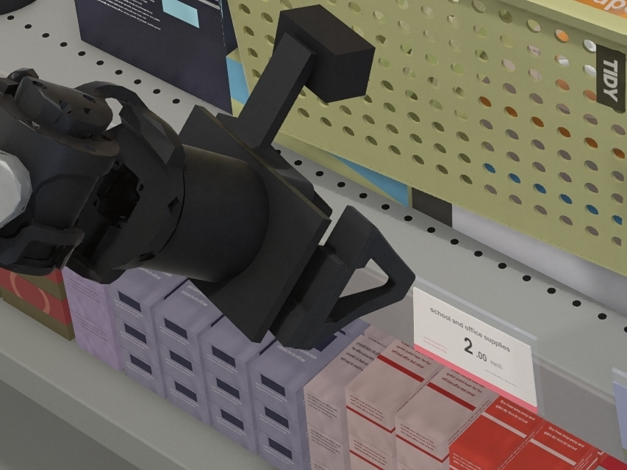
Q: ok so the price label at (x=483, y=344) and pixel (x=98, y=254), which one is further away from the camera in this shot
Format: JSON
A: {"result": "price label at (x=483, y=344)"}
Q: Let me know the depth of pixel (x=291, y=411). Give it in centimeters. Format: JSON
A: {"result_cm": 137.4}
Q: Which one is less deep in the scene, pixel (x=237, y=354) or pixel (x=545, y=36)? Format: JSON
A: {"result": "pixel (x=545, y=36)"}
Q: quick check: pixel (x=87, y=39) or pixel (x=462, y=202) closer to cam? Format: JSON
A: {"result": "pixel (x=462, y=202)"}
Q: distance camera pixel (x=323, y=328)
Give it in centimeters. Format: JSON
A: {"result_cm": 89.5}
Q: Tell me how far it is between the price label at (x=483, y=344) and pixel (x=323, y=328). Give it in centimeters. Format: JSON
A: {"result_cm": 23.1}
